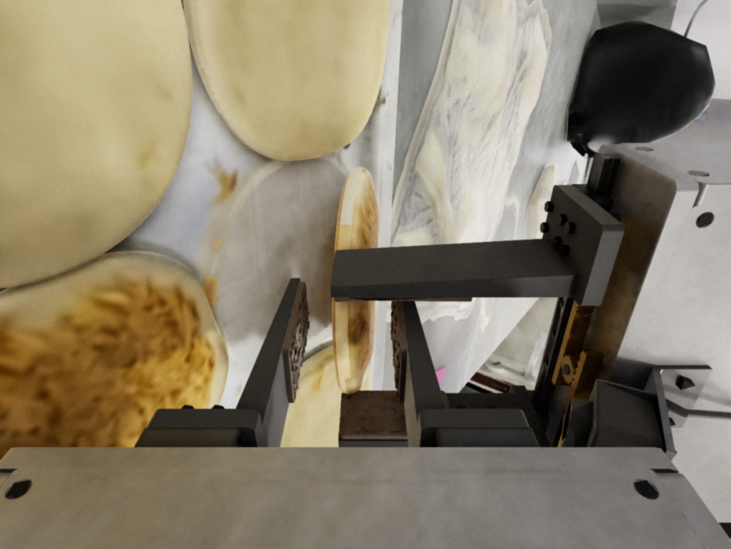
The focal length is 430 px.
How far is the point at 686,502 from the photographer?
86 mm

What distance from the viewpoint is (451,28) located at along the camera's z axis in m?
0.29

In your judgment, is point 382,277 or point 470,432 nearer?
point 470,432

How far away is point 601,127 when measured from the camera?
0.79 m

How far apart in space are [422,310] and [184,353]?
0.26m

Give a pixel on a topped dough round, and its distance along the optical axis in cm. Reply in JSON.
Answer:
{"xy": [360, 315], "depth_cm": 17.2}

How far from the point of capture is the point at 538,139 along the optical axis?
62.6cm

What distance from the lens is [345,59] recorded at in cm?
18.4

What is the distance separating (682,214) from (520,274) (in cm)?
4.4

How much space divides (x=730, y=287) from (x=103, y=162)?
179 millimetres

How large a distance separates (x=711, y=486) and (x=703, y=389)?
0.06 m

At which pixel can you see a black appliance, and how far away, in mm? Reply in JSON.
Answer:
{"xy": [645, 98], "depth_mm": 740}

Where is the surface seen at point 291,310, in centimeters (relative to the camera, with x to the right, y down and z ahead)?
(-2.7, 1.3, 16.1)

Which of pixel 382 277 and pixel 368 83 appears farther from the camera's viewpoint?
pixel 368 83

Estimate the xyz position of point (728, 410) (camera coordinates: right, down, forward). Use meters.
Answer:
(0.126, 0.047, 0.151)

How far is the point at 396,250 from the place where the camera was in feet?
0.51

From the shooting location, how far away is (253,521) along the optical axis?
83 mm

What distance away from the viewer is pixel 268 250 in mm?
193

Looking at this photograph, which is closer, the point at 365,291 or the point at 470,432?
the point at 470,432
